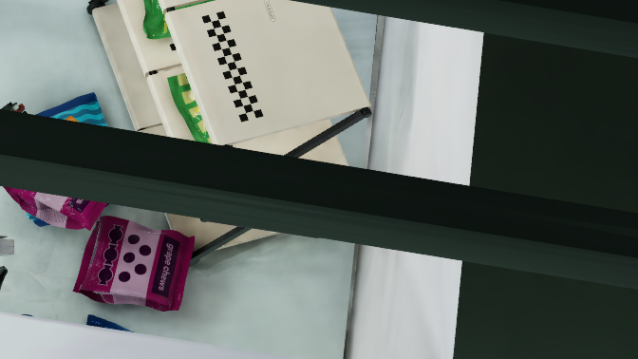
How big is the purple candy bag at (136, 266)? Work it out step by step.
Physical size ≈ 16.8 cm
Edges: (83, 254), (185, 277)
Size in the image = √((185 − 83)² + (277 − 254)²) = 105 px
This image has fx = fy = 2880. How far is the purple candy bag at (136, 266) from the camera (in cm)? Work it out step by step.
Distance = focal length × physical size ÷ size in the image = 2880 × 16.8 ÷ 105 = 460.8 cm
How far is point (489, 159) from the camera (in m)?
5.647
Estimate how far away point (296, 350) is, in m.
4.549
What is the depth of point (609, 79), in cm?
576.9
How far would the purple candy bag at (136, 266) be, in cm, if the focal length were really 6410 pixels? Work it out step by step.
Distance = focal length × physical size ÷ size in the image = 6410 × 16.8 ÷ 105 = 1025.6 cm
